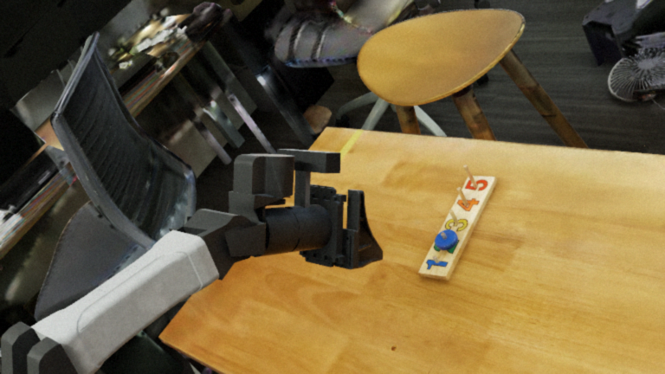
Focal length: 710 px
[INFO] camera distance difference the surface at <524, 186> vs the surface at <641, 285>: 237 millimetres
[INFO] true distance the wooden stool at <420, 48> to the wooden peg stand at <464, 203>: 533 millimetres
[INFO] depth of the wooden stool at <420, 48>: 1609 millimetres
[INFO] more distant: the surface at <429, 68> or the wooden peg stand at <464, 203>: the surface at <429, 68>
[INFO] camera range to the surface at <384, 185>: 1376 millimetres
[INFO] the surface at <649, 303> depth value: 925 millimetres
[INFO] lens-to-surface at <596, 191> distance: 1101 millimetres
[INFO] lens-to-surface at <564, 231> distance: 1078 millimetres
